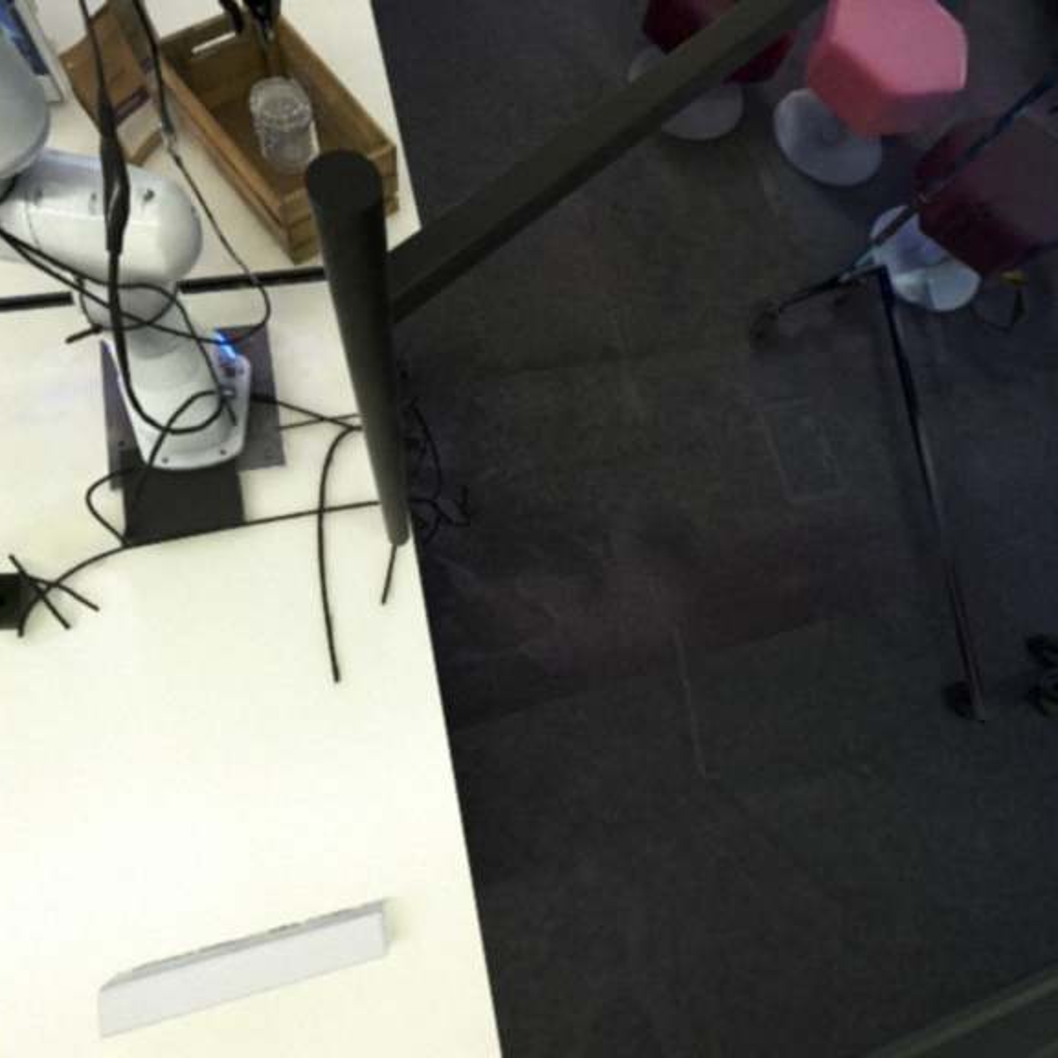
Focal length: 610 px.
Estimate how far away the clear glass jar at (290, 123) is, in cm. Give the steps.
Real size ≈ 9.3 cm
Opposite edges: (257, 130), (311, 120)
Apparent size = sqrt((311 - 257)^2 + (130 - 120)^2) = 55 px
Depth = focal length * real size / apparent size = 610 * 9.3 / 55 = 103.1 cm
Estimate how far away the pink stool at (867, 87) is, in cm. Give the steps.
Real size ≈ 47.2 cm
Opposite edges: (808, 58), (936, 120)
Apparent size = sqrt((936 - 808)^2 + (120 - 58)^2) = 142 px
Depth = focal length * real size / apparent size = 610 * 47.2 / 142 = 202.8 cm
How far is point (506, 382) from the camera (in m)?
1.874
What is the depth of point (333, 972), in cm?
79.5
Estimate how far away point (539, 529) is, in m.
1.775
